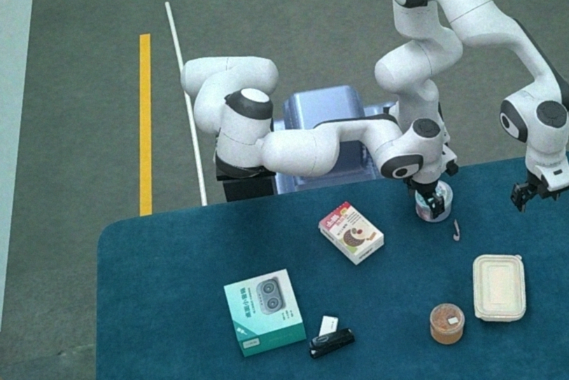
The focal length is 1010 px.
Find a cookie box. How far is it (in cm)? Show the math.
Pixel: (349, 239)
Edge pixels: (331, 213), (372, 252)
Apparent span = √((372 - 331)² + (252 - 213)²) = 57 px
Physical span ≈ 15.7 cm
Depth = focal length · physical span / apparent span = 1010 · 15.7 / 57 = 278.2 cm
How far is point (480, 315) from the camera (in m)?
2.519
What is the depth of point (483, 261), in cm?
261.7
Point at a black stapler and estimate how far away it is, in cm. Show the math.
Pixel: (327, 343)
Edge pixels: (309, 350), (352, 332)
Apparent span = √((352 - 309)² + (350 - 332)²) = 47 px
Physical span ≈ 11.8 cm
Depth = focal length · physical span / apparent span = 1010 · 11.8 / 47 = 253.6 cm
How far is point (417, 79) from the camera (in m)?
2.628
